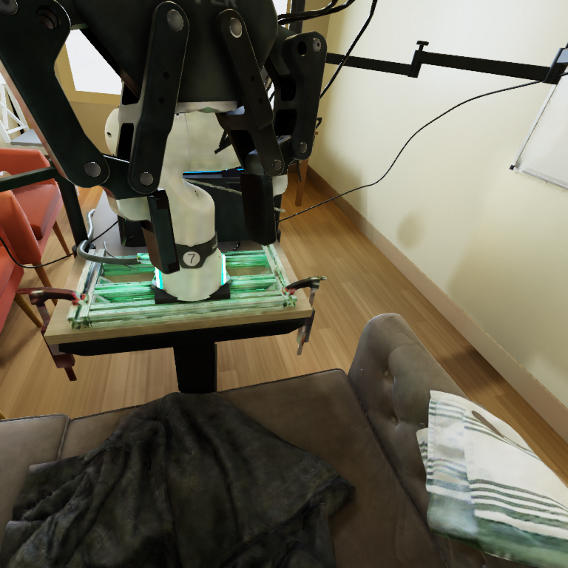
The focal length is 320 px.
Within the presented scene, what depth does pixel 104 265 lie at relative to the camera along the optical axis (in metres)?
0.83

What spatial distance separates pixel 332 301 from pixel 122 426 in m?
1.55

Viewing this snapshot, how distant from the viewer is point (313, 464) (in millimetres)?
738

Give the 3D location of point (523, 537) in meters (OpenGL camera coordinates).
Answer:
(0.380, -0.401, -0.509)

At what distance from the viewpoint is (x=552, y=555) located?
18.82 inches

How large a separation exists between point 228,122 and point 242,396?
0.88 m

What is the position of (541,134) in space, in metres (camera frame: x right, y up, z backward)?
(1.200, 0.696, -1.503)

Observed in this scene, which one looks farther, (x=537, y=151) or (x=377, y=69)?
(x=537, y=151)

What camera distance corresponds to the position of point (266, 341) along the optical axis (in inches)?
69.88

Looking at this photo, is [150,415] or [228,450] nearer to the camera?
[228,450]

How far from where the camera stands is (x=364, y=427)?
89.8 centimetres

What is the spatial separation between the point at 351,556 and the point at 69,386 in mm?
1324

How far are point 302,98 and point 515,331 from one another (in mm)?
1983

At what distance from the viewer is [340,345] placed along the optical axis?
1819mm

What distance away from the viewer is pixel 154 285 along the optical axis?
0.76 meters

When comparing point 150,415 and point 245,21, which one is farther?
point 150,415

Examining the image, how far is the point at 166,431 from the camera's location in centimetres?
76.0
